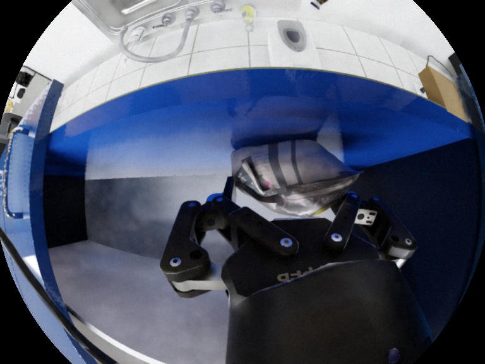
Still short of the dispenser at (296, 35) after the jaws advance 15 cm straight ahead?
Yes

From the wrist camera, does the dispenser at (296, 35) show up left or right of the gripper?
right

